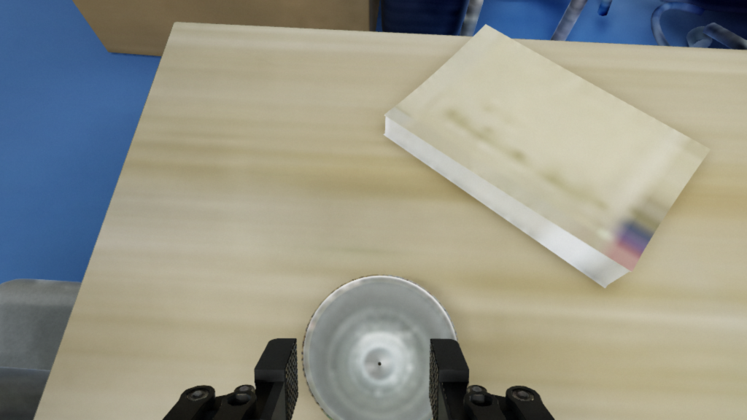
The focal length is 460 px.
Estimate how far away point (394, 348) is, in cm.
28.0
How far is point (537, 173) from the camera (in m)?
0.313
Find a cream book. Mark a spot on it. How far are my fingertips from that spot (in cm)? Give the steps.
Where the fingertips would meet: at (363, 374), depth ≈ 13.1 cm
Cream book: at (471, 119), depth ≈ 33.7 cm
Forward = object depth - fingertip depth = 33.7 - 13.1 = 20.6 cm
Right of the fingertips ≈ 7.5 cm
Down from the fingertips ≈ -11.3 cm
Distance = sqrt(forward^2 + right^2 + down^2) = sqrt(20.6^2 + 7.5^2 + (-11.3)^2) = 24.7 cm
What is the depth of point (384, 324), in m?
0.282
